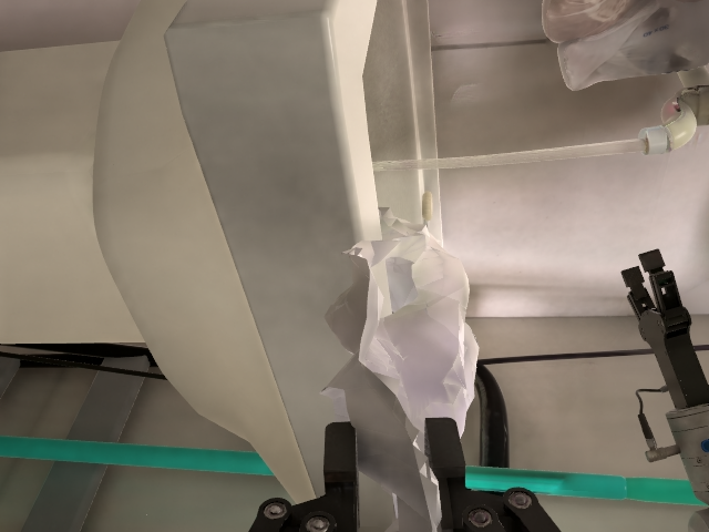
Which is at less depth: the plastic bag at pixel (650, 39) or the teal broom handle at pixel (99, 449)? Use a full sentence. Of the plastic bag at pixel (650, 39) and the teal broom handle at pixel (99, 449), nearest the camera position is the plastic bag.
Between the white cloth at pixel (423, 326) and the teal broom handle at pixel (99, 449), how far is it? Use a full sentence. The vector from the teal broom handle at pixel (99, 449) to the white cloth at pixel (423, 326) has a length of 72.1 cm.
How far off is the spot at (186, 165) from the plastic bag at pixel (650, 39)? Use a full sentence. Going straight from the plastic bag at pixel (650, 39) to the spot at (186, 165) covers 45.3 cm.
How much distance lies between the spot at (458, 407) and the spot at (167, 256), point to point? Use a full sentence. From the spot at (458, 407) to the spot at (167, 256) it is 23.5 cm.
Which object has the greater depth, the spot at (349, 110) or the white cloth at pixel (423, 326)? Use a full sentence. Out of the spot at (349, 110) and the white cloth at pixel (423, 326), the one further from the camera is the white cloth at pixel (423, 326).
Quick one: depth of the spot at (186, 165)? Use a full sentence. The z-distance from the camera to the spot at (186, 165) is 34.9 cm.
